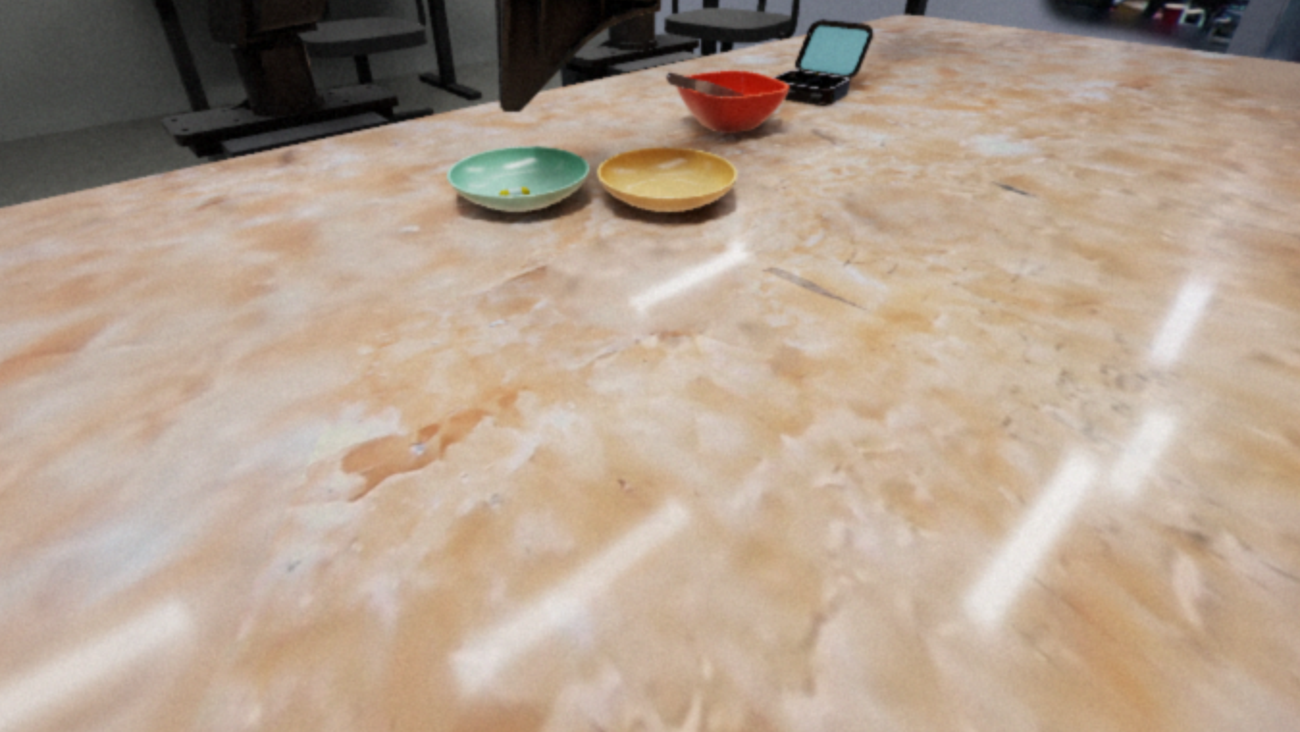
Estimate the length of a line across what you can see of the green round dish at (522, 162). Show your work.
Physical span: about 9.6 cm
Opposite edges: (447, 179), (585, 179)
Span in the image = 585 - 447 = 138 px
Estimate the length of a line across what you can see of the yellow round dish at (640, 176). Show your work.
Physical span: about 9.6 cm
Opposite edges: (598, 179), (735, 179)
Span in the image = 735 - 598 = 137 px
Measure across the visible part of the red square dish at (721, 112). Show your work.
Physical span: about 8.8 cm
Opposite edges: (683, 102), (781, 102)
Span in the image = 781 - 683 = 98 px
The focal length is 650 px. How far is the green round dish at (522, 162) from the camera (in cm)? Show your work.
Distance = focal length * physical span / span in the image = 650 * 9.6 / 138 = 45.2 cm
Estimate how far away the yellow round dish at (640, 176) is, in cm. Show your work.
Distance = focal length * physical span / span in the image = 650 * 9.6 / 137 = 45.5 cm
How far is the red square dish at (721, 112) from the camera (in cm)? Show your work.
Distance = focal length * physical span / span in the image = 650 * 8.8 / 98 = 58.4 cm
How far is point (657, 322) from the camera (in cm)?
33.1
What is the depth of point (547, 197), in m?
0.428
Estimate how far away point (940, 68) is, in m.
0.814
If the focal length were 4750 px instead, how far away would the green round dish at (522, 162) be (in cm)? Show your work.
Distance = focal length * physical span / span in the image = 4750 * 9.6 / 138 = 330.4 cm
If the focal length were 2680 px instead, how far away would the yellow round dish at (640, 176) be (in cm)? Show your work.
Distance = focal length * physical span / span in the image = 2680 * 9.6 / 137 = 187.8 cm
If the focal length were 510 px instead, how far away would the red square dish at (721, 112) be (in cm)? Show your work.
Distance = focal length * physical span / span in the image = 510 * 8.8 / 98 = 45.8 cm
